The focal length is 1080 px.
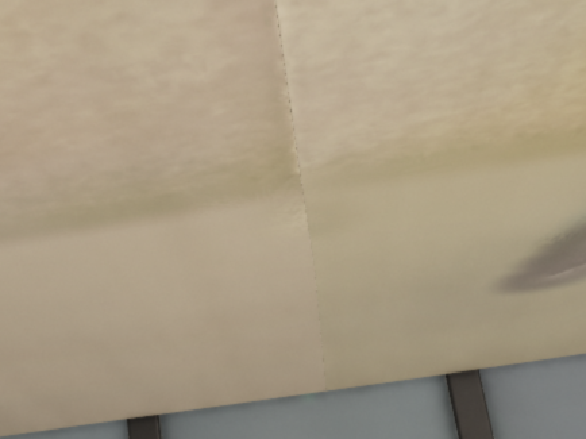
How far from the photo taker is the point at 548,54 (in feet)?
1.829

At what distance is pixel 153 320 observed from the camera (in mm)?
920

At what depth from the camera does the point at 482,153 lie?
26.40 inches

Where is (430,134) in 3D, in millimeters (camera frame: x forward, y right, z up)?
(630, 78, 49)

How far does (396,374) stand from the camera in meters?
1.287

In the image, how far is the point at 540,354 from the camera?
1.294 m

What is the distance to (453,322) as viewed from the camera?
1.077 m

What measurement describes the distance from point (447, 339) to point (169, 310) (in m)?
0.366

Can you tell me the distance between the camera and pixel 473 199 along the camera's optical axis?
0.747 meters

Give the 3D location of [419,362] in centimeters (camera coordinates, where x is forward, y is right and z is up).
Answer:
(123.9, 13.9, -16.0)

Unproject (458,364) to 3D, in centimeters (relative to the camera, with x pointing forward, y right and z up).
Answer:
(127.8, 18.8, -16.5)

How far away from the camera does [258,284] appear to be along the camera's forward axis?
0.864m

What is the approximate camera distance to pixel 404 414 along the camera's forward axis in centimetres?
133.6

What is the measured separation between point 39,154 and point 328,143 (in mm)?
164
